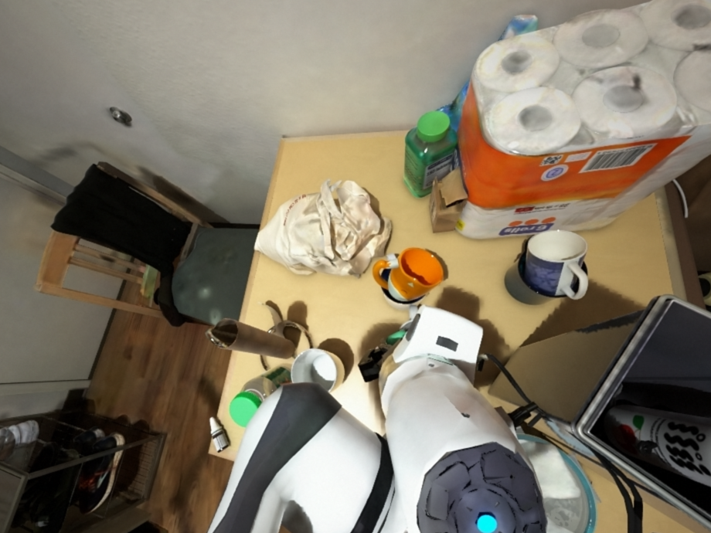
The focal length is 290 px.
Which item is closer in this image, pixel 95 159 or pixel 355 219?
pixel 355 219

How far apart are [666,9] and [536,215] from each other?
30.0cm

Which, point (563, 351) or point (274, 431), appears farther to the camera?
point (563, 351)

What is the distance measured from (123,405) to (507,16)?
7.207 ft

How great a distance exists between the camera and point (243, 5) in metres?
0.556

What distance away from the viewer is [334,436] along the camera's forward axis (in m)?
0.215

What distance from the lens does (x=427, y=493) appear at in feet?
0.533

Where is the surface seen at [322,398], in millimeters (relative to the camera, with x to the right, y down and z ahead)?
(-33, 110, 234)

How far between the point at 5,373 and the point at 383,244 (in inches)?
72.47

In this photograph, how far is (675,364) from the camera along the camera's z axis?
367mm

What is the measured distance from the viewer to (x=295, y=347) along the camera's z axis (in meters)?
0.664

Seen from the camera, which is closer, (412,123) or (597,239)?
(597,239)

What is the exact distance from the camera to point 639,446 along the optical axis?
28.3 centimetres

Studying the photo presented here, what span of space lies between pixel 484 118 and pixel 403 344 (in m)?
0.361

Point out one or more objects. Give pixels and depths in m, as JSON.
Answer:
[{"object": "paper roll pack", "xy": [638, 79], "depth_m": 0.443}, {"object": "orange mug", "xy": [413, 272], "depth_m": 0.612}, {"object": "small cardboard box", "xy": [451, 191], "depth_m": 0.607}, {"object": "cream cloth bag", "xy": [311, 247], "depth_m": 0.607}]

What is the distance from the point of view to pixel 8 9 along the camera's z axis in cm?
55.3

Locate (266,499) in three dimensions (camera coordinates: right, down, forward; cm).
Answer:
(-5.9, 14.5, 16.9)

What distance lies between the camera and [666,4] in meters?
0.474
